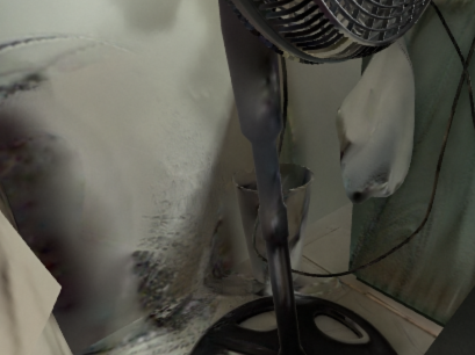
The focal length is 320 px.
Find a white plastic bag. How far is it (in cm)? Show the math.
Location: (371, 158)
Edge pixels: (335, 120), (414, 120)
Size in the image = 414 − 335 = 79 px
Actual size ≈ 17.3 cm
Depth = focal length × actual size ÷ size in the image = 320 × 17.3 ÷ 79 = 70.1 cm
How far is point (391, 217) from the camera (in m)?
0.83
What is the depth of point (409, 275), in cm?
83.6
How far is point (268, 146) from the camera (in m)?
0.53
